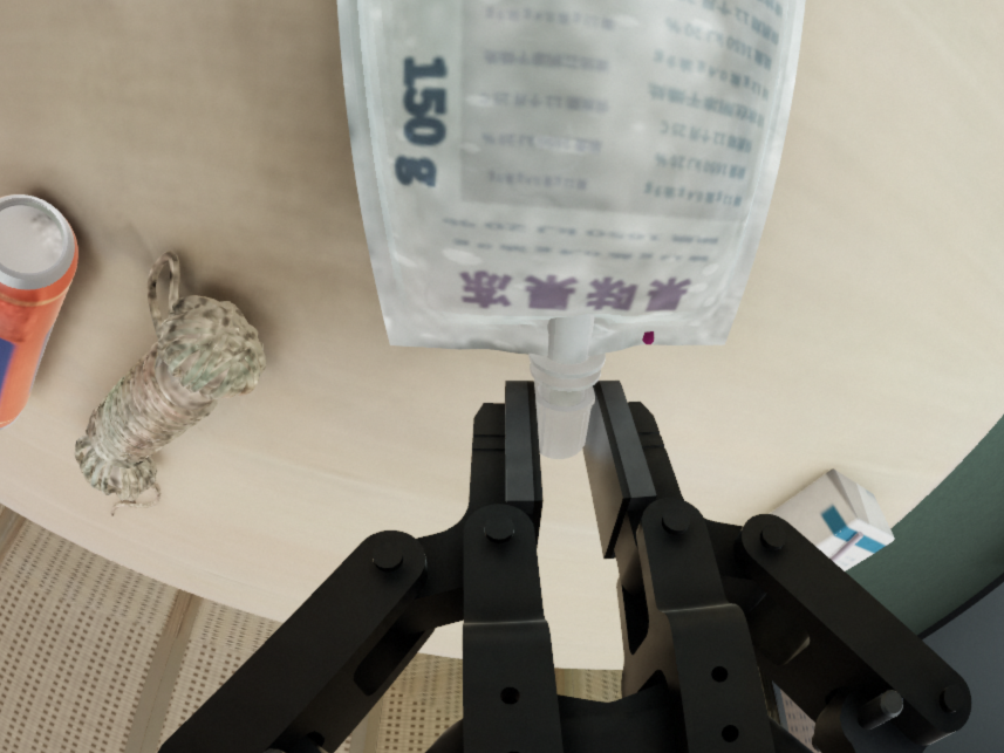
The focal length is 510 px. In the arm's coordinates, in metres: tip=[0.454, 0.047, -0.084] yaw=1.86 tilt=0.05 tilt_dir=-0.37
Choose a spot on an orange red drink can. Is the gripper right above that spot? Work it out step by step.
Orange red drink can: at (19, 273)
Going straight down, the gripper lands at: (559, 410)
Error right in the image ~ -0.186 m
Error up in the image ~ 0.033 m
Image right, in the arm's axes = (cos(yaw), sin(yaw)) = (cos(1.86), sin(1.86)) = (-0.285, 0.958)
Image up, in the arm's axes = (-sin(yaw), cos(yaw)) = (-0.958, -0.285)
Move = error right * image right + error up * image up = -0.186 * (-0.285, 0.958) + 0.033 * (-0.958, -0.285) = (0.021, -0.188) m
New position = tip + move = (0.454, 0.047) + (0.021, -0.188) = (0.475, -0.141) m
Distance to move = sqrt(0.021**2 + (-0.188)**2) = 0.189 m
Lined up (within 0.02 m)? 0.189 >= 0.02, so no
